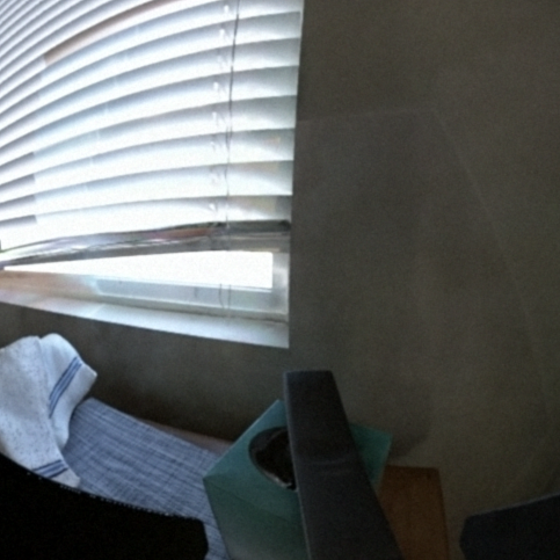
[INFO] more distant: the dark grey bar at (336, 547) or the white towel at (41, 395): white towel
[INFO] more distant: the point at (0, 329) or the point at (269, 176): point at (0, 329)
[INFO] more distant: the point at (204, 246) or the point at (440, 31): point at (204, 246)
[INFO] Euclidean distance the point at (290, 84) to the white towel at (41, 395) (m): 0.522
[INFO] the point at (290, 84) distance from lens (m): 0.370
